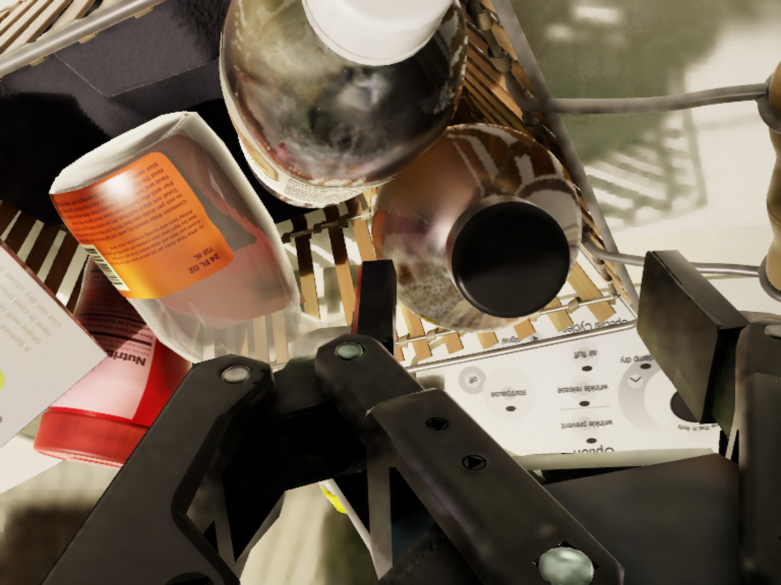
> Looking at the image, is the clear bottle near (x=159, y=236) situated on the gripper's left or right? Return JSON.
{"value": "left"}
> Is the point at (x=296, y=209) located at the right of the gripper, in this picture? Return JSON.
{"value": false}
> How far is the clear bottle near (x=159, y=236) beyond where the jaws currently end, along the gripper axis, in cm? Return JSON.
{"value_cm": 13.0}
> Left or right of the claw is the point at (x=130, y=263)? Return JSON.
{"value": "left"}
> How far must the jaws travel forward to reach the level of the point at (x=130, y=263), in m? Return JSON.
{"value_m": 0.134}
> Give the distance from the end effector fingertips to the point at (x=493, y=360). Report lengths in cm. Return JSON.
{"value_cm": 31.7}
